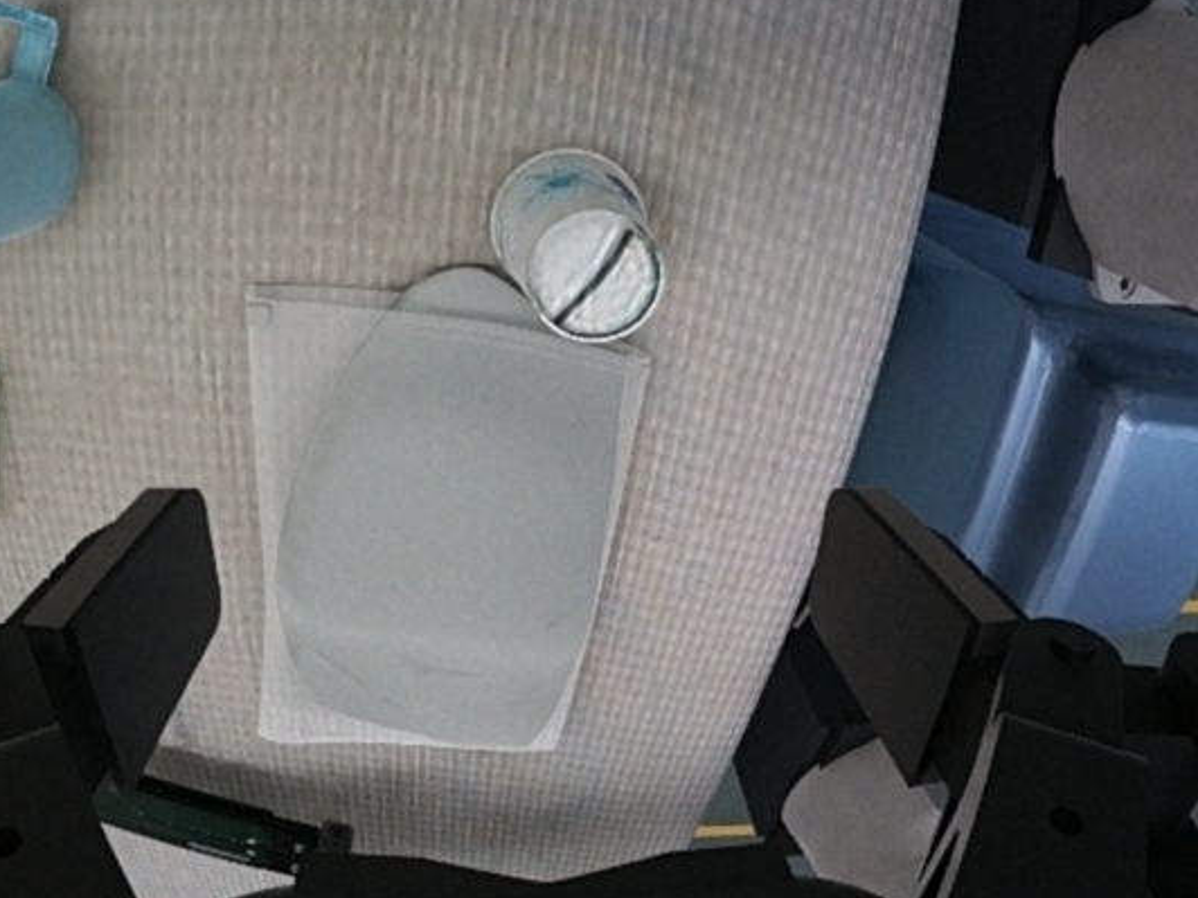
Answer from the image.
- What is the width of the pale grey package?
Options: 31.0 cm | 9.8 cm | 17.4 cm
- 17.4 cm
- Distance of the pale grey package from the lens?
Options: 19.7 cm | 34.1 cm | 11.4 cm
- 34.1 cm
